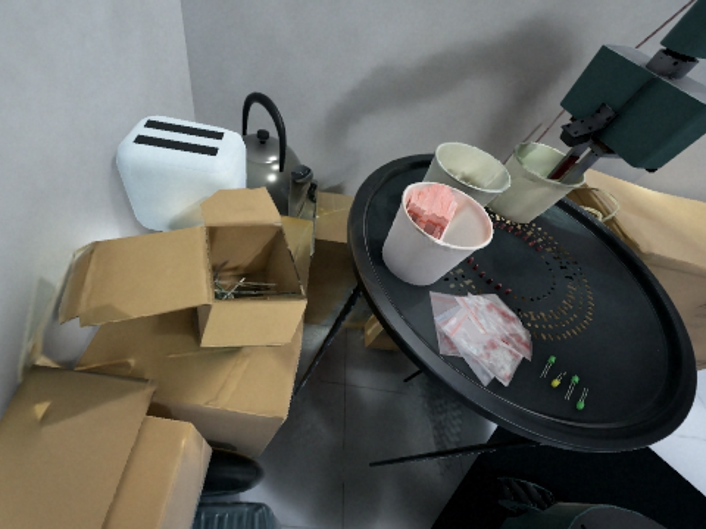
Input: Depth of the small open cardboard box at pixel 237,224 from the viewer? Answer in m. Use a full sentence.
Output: The distance from the camera to the small open cardboard box at pixel 237,224 is 0.363 m.
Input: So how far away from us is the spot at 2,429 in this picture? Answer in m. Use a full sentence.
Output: The depth of the spot at 2,429 is 0.226 m.
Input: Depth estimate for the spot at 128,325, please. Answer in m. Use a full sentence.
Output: From the lens, the spot at 128,325 is about 0.356 m away.
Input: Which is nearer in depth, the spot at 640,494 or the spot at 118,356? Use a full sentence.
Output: Measured from the camera, the closer of the spot at 640,494 and the spot at 118,356 is the spot at 118,356.
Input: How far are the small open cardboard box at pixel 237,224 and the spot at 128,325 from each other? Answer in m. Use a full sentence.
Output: The small open cardboard box at pixel 237,224 and the spot at 128,325 sit about 0.202 m from each other.
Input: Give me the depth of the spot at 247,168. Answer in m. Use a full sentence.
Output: The camera sees the spot at 247,168 at a depth of 0.578 m.
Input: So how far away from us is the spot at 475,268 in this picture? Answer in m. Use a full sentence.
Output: Measured from the camera, the spot at 475,268 is 0.443 m away.
